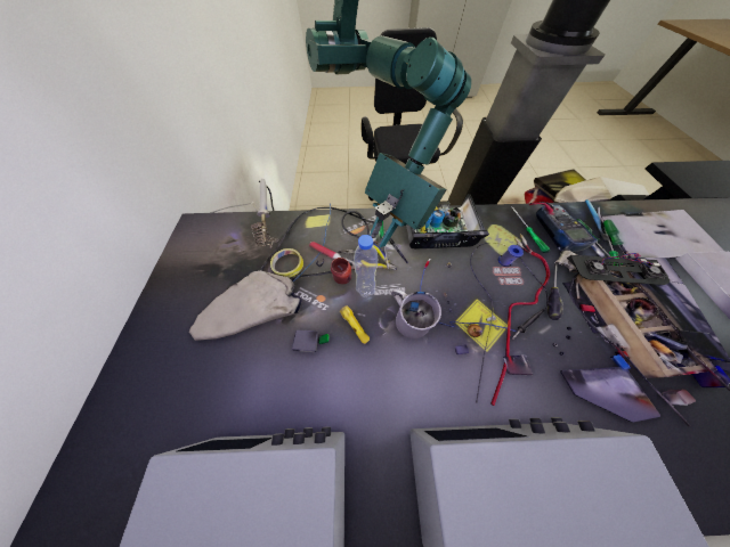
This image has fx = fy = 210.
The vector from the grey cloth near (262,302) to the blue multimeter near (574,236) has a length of 88.8 centimeters.
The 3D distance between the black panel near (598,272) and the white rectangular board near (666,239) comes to 36.2 centimeters.
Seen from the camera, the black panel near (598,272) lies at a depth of 54.5 centimeters.
